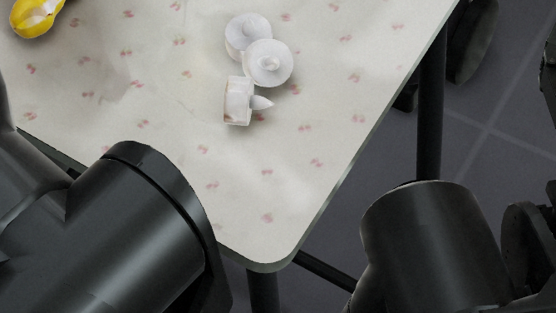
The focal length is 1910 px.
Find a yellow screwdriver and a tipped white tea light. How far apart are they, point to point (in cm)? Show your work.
Yellow screwdriver: at (31, 18), depth ≈ 149.3 cm
Tipped white tea light: at (240, 86), depth ≈ 144.1 cm
Difference across the image ≈ 17.2 cm
Depth difference = 149.3 − 144.1 = 5.2 cm
Distance = √(difference across the image² + depth difference²) = √(17.2² + 5.2²) = 18.0 cm
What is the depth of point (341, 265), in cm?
264.7
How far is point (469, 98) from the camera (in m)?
2.774
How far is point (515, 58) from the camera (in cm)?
280.5
